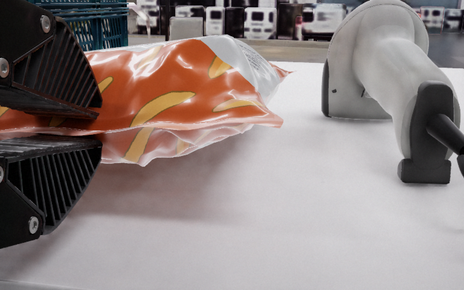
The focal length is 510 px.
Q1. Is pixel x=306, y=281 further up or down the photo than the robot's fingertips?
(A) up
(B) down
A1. B

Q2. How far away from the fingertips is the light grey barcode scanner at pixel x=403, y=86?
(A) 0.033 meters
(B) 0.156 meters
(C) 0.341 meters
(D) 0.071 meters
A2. B

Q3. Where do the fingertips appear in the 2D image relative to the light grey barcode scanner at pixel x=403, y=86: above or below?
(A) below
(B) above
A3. A

